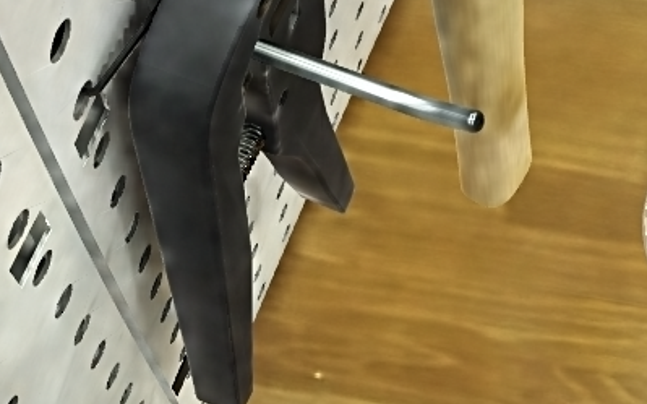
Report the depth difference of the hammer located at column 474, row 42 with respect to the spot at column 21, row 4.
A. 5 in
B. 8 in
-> B.
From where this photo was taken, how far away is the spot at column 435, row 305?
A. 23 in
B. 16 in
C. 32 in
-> A.
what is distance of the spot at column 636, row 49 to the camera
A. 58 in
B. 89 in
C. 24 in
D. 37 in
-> C.
